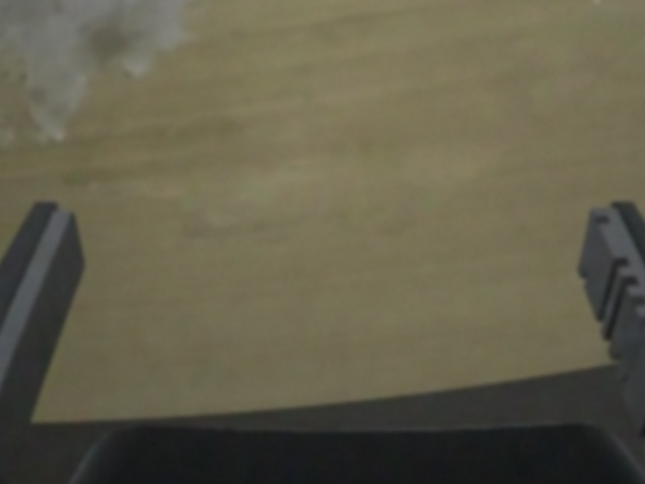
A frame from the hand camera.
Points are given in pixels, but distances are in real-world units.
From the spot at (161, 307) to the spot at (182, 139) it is 0.090 m.
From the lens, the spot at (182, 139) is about 0.423 m away.
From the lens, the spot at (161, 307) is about 0.408 m away.
